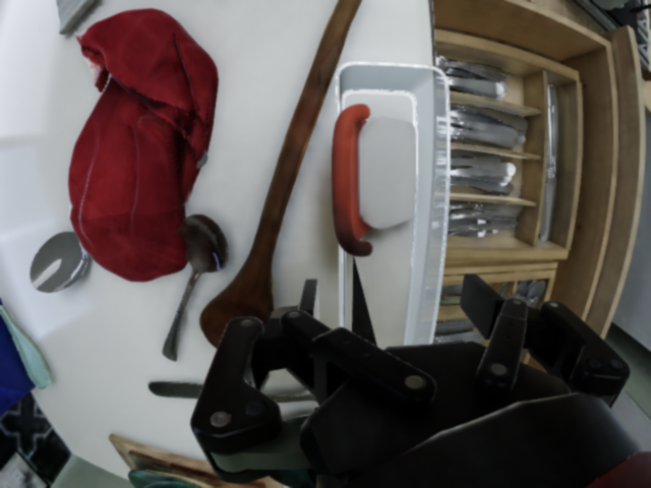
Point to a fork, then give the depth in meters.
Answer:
[489,176], 0.367 meters

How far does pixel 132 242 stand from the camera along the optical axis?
0.19 meters

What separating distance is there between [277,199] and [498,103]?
32.4 centimetres

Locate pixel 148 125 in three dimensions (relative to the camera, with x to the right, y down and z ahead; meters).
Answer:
(-0.122, -0.082, 0.165)

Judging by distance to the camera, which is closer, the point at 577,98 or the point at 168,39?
the point at 168,39

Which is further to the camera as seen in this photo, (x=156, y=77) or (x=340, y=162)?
(x=156, y=77)

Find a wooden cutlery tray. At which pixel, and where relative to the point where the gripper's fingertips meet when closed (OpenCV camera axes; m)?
(557, 80), offset (0.320, -0.275, 0.131)

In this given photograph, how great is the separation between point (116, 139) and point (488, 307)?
0.27 meters

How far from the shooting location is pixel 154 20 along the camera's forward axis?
0.465 ft

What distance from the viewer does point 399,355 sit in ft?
0.29

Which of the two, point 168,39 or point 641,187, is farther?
point 641,187

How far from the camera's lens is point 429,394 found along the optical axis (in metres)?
0.06

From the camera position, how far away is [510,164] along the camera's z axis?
1.175 feet

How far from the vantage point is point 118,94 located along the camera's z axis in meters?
0.17

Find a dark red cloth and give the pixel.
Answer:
[125,154]

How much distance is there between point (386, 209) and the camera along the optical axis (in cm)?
17.3

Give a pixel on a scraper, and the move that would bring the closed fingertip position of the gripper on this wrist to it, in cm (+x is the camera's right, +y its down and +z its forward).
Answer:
(386, 193), offset (-0.2, -5.3, 0.2)

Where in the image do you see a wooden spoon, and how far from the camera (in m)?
[238, 298], 0.212 m

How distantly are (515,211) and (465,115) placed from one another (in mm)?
163

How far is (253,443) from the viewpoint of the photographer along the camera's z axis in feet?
0.20

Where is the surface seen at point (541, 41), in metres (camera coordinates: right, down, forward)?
(0.329, -0.309, 0.281)

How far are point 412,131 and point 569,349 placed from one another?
0.15m
